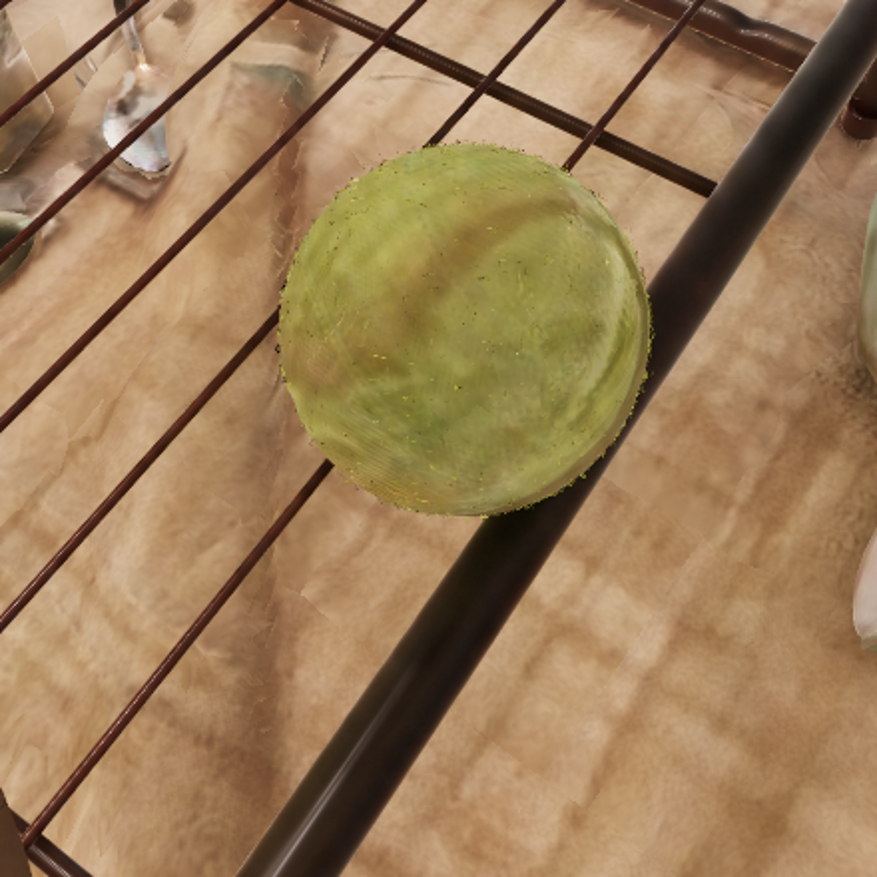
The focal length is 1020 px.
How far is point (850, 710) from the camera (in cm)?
31.3
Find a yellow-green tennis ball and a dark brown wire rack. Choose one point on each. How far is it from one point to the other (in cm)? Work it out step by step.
Yellow-green tennis ball: pixel (471, 309), depth ≈ 14.7 cm
Dark brown wire rack: pixel (351, 768), depth ≈ 16.6 cm
Gap in the image plane ≈ 7.5 cm
Depth gap = 16.6 - 14.7 = 1.9 cm
Straight-line distance = √(gap in the image plane² + depth gap²) = √(7.5² + 1.9²) = 7.7 cm
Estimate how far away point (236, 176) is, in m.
0.39
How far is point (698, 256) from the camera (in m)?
0.21
